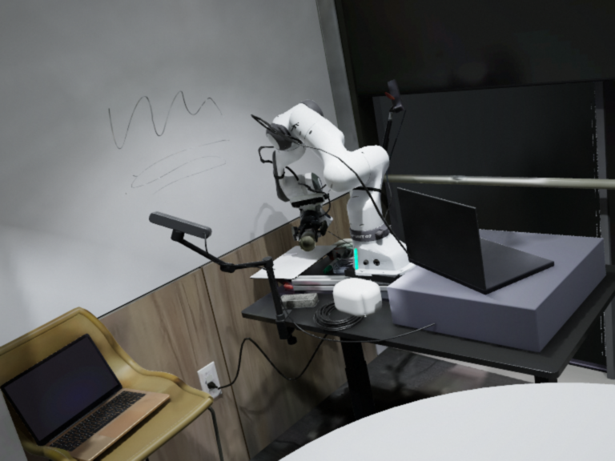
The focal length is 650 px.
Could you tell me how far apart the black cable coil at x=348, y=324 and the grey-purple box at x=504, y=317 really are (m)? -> 0.48 m
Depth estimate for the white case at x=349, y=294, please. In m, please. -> 1.93 m
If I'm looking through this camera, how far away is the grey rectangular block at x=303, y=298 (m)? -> 2.14 m
